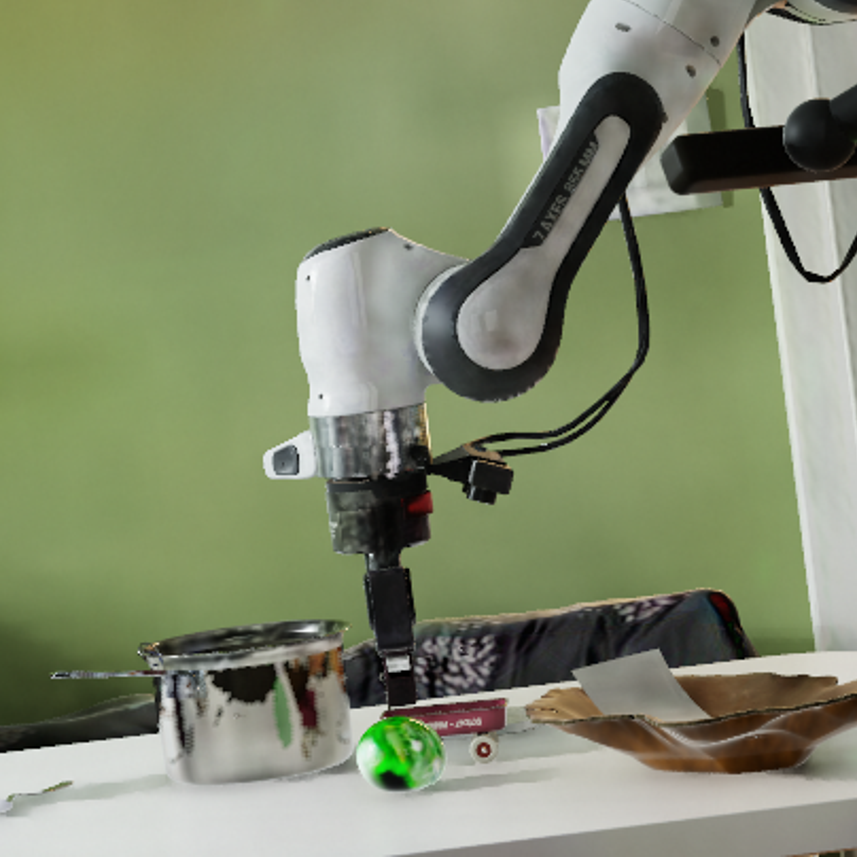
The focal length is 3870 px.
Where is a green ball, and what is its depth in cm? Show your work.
Location: (414, 747)
Edges: (356, 755), (444, 755)
Apparent size = 444 − 356 = 88 px
Real size ≈ 6.6 cm
Distance = focal length × real size ÷ apparent size = 3870 × 6.6 ÷ 88 = 290.2 cm
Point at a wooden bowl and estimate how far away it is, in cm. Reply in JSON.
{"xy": [766, 726], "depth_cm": 270.1}
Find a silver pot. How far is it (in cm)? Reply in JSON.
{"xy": [259, 681], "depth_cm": 300.2}
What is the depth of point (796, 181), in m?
2.506
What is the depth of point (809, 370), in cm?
389.1
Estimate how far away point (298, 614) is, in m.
3.952
